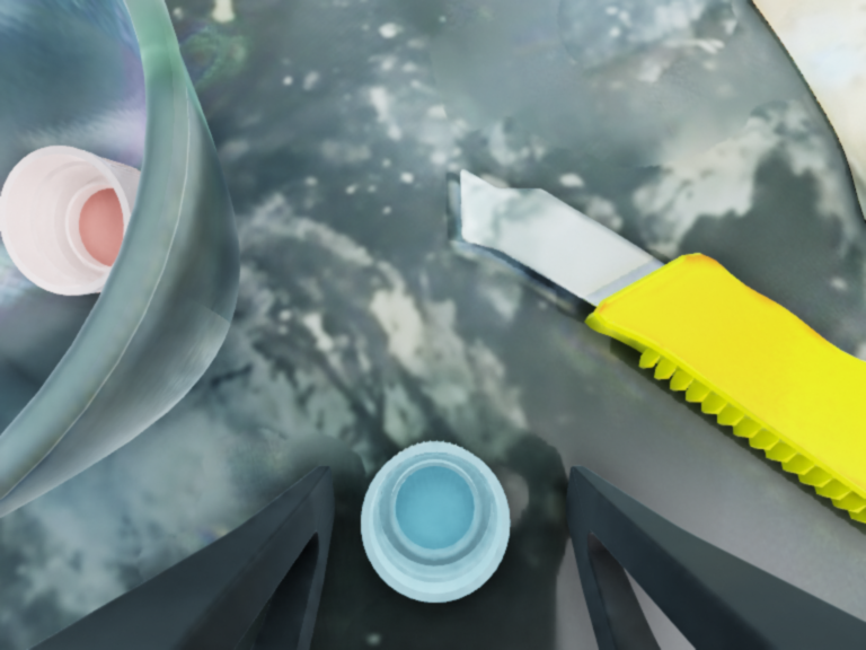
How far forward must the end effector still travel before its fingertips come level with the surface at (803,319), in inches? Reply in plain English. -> Counting only the direction the gripper points, the surface at (803,319) is ahead of the jaw tips by 1.0 in.
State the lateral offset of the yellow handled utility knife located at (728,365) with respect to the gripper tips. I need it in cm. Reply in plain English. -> Taken left-right from the claw, the yellow handled utility knife located at (728,365) is located 6.5 cm to the right.
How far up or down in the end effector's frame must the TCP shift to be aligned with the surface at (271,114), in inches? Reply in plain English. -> The gripper's vertical error to the surface at (271,114), expressed in its own frame, is 3.4 in up.
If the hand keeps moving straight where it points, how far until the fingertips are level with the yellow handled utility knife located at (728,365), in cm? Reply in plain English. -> The forward distance from the fingertips along the approach axis to the yellow handled utility knife located at (728,365) is 0.8 cm.
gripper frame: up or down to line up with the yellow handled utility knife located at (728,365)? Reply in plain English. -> In gripper coordinates, pointing straight at the yellow handled utility knife located at (728,365) requires the gripper to move up.
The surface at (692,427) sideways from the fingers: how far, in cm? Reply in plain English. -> Laterally, the surface at (692,427) lies away from the gripper tips by 6.2 cm to the right.
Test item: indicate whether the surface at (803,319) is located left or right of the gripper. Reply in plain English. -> Horizontally, the surface at (803,319) is offset from the gripper to the right.
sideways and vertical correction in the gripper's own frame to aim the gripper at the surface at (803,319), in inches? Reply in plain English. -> The in-plane displacement from the gripper axis to the surface at (803,319) amounts to 3.7 in to the right and 1.3 in up.
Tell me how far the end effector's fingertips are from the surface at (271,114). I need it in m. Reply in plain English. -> The separation between the fingertips and the surface at (271,114) measures 0.115 m.
